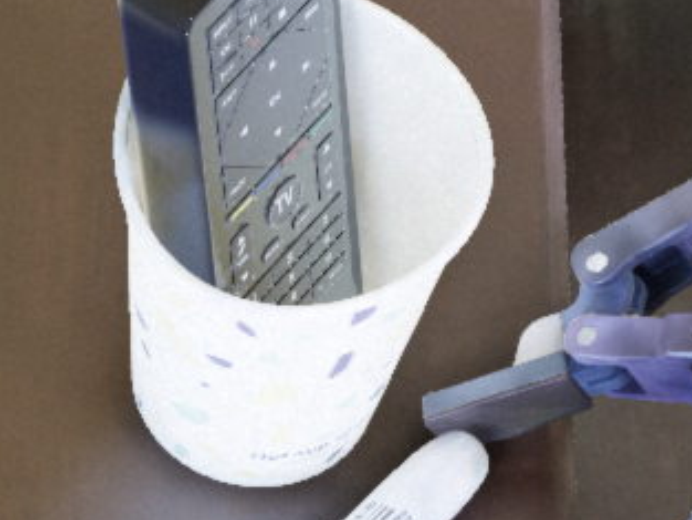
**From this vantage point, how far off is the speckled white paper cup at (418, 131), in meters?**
1.37 m

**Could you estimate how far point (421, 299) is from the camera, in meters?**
1.35 m

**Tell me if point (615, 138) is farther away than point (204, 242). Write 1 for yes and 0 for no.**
1

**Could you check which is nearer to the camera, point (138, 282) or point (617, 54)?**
point (138, 282)

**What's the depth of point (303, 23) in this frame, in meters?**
1.33 m

